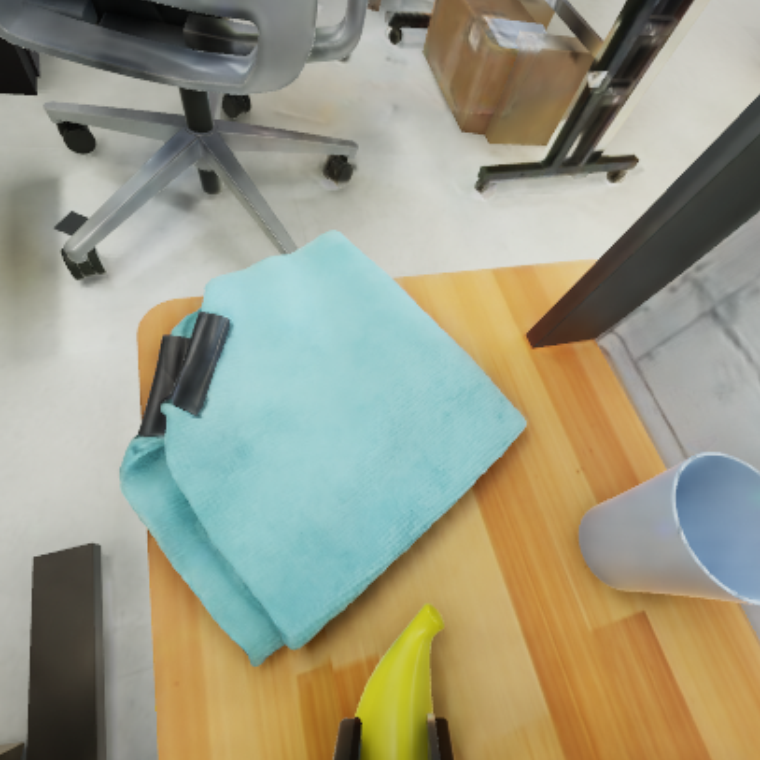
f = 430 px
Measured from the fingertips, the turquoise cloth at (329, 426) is 11.2 centimeters away.
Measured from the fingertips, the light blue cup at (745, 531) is 14.8 centimeters away.
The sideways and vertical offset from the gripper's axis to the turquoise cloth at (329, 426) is 2.8 centimeters to the left and 9.5 centimeters up.
